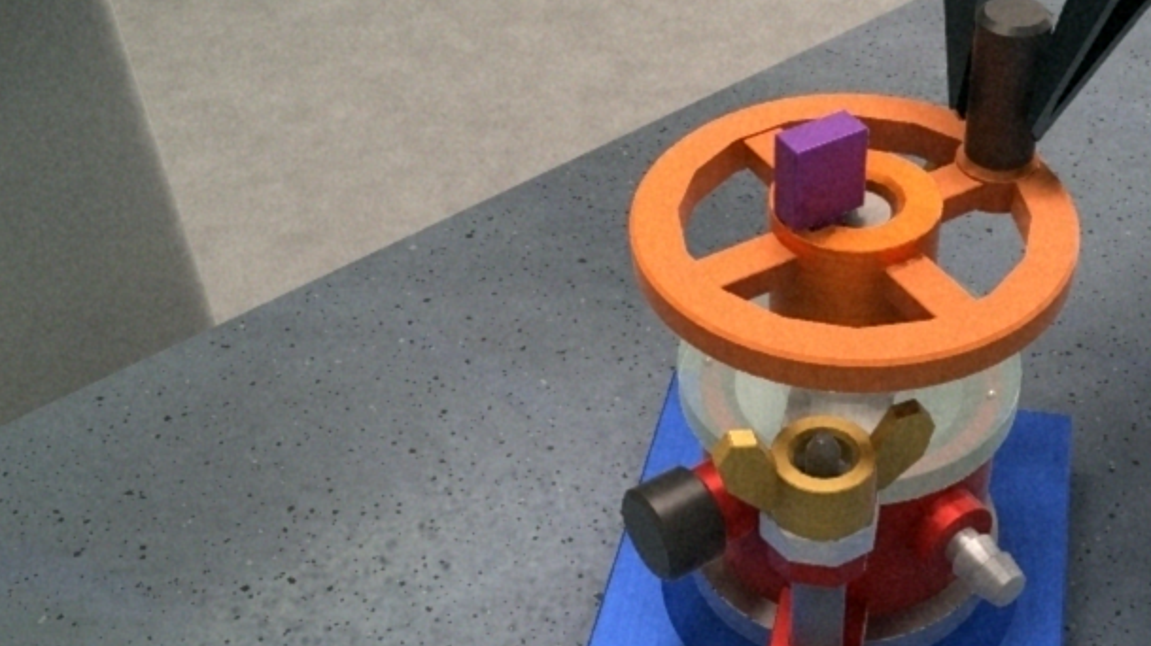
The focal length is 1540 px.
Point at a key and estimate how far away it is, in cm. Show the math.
Location: (813, 178)
Edges: (821, 117), (821, 228)
Apparent size = 228 - 117 = 111 px
True size: about 2.3 cm
Distance = focal length * true size / apparent size = 1540 * 2.3 / 111 = 31.9 cm
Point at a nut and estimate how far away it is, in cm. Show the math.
Location: (870, 465)
Edges: (729, 494), (916, 461)
Apparent size = sqrt((916 - 729)^2 + (494 - 461)^2) = 190 px
True size: about 4.0 cm
Distance = focal length * true size / apparent size = 1540 * 4.0 / 190 = 32.4 cm
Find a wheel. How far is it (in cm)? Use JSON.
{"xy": [894, 297], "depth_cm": 31.7}
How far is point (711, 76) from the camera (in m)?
2.001
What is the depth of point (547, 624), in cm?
42.5
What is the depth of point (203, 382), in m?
0.493
